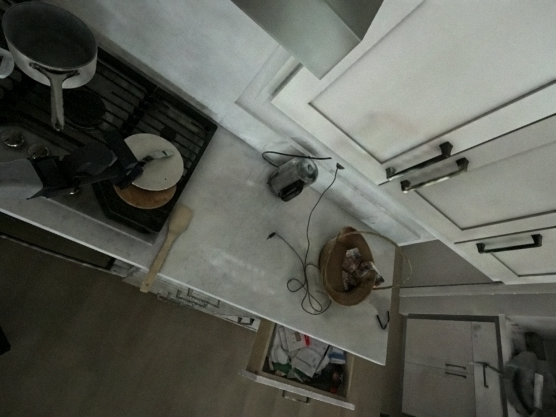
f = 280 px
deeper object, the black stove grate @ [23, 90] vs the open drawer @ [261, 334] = open drawer
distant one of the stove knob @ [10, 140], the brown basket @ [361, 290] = brown basket
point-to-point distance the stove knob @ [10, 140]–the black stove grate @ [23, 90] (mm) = 168
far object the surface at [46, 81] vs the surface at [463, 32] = surface at [46, 81]
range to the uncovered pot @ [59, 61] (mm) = 838
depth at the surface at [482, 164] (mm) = 591
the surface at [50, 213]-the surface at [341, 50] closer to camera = surface at [341, 50]
